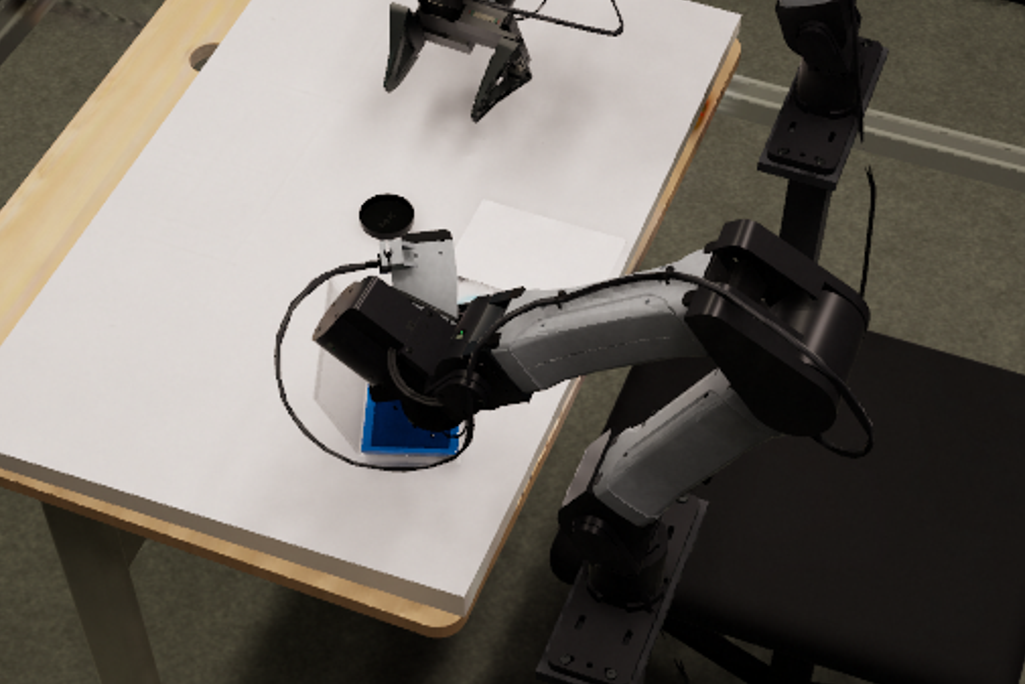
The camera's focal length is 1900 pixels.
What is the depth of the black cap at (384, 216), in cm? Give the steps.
Actual span ≈ 5.3 cm
Opposite edges: (359, 216), (414, 216)
Apparent span = 414 − 359 = 55 px
Distance from the camera = focal length × actual span / apparent span = 1900 × 5.3 / 55 = 183.1 cm
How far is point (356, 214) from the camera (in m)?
1.841
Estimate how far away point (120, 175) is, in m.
1.894
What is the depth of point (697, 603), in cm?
180.4
